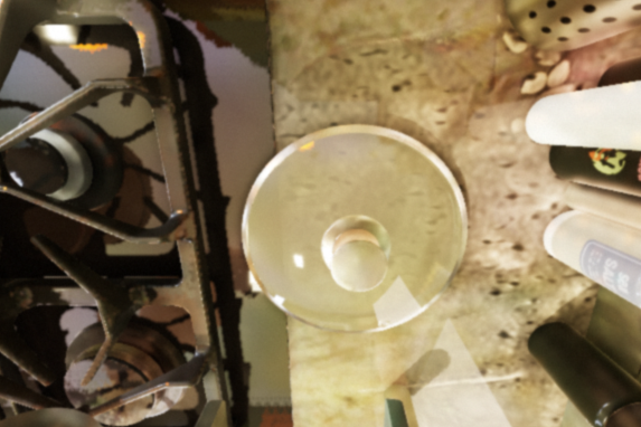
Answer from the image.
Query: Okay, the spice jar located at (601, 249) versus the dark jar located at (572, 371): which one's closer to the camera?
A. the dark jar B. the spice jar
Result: B.
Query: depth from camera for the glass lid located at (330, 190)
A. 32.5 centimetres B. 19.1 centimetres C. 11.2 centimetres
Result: B.
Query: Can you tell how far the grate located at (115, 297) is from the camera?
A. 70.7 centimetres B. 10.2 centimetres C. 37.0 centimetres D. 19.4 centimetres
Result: D.
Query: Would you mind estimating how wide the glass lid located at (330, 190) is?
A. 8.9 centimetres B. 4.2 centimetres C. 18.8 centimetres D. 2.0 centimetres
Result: C.
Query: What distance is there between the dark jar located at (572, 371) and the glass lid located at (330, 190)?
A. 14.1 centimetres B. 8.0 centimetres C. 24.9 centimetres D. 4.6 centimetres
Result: C.
